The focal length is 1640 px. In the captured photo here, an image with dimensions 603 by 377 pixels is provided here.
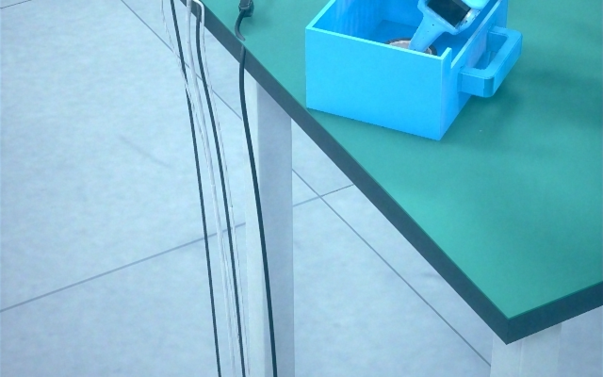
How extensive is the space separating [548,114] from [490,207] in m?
0.142

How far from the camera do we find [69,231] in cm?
246.6

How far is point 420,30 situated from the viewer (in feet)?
4.441

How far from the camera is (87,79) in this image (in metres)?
2.808

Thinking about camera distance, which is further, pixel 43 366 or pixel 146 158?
pixel 146 158

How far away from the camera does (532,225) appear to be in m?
1.241

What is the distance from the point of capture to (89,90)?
109.43 inches

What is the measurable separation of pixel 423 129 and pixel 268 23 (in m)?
0.227

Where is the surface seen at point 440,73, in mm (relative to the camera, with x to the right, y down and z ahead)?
(110, -91, 1294)

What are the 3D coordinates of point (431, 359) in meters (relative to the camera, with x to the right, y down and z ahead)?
(0.177, 0.233, 2.230)

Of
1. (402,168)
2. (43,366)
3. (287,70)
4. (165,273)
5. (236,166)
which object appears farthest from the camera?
(236,166)

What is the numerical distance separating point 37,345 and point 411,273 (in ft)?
1.791

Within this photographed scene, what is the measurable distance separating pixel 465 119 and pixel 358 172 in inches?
4.31

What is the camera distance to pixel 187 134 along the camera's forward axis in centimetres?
267.2

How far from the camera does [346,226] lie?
247.0 cm

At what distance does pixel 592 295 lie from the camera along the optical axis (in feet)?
3.915

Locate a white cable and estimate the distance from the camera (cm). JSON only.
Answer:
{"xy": [202, 116], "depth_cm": 162.3}

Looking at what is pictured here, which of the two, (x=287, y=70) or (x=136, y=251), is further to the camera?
(x=136, y=251)
